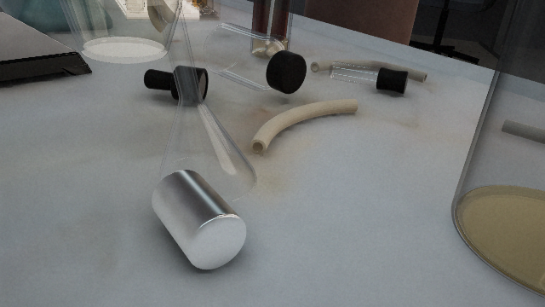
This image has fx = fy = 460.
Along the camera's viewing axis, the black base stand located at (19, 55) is 256 millimetres out.
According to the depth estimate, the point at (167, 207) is 138 millimetres from the camera.
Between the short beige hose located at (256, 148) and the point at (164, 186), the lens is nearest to the point at (164, 186).
